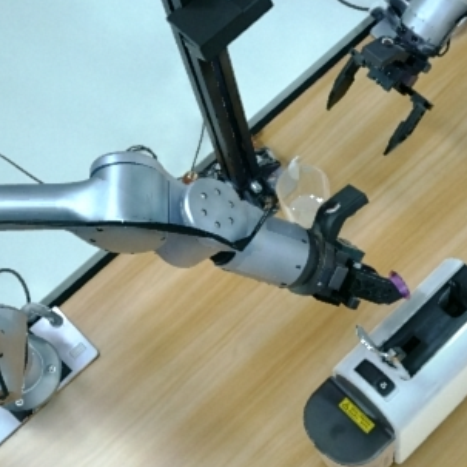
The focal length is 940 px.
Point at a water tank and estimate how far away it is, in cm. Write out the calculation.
Position in the image: (339, 443)
Edge pixels: (322, 458), (369, 410)
Size in pixels = √((369 - 322)² + (458 - 410)²) = 67 px
Physical size ≈ 7.6 cm
Distance from the camera = focal length × physical size / size in pixels = 940 × 7.6 / 67 = 106.6 cm
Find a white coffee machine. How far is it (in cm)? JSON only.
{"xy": [413, 376], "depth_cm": 101.7}
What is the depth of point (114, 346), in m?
1.290
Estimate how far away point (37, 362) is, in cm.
123.4
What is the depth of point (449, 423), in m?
1.212
